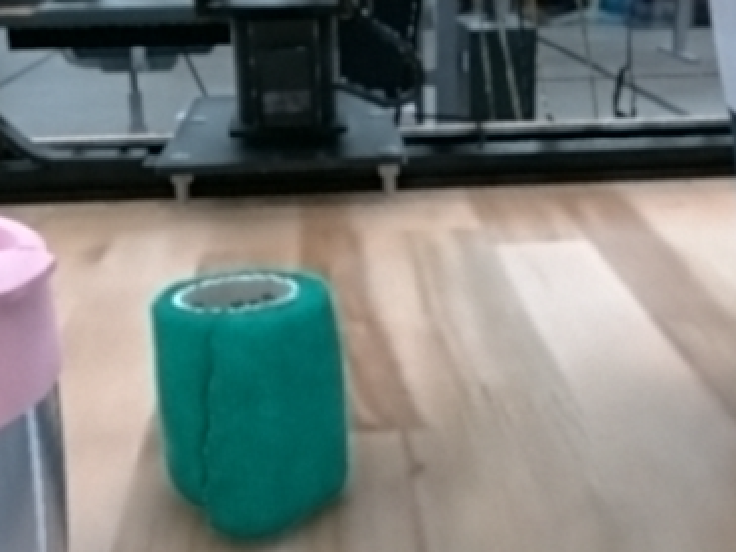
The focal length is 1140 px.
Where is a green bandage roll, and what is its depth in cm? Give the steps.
Location: (252, 473)
Edges: (239, 271), (266, 537)
Size in pixels = sqrt((266 - 239)^2 + (537 - 271)^2) = 267 px
Actual size: about 7.0 cm
Depth = focal length * actual size / size in pixels = 1140 * 7.0 / 267 = 29.9 cm
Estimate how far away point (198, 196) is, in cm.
60.8
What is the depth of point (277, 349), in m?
0.276
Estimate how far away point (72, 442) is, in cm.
33.8
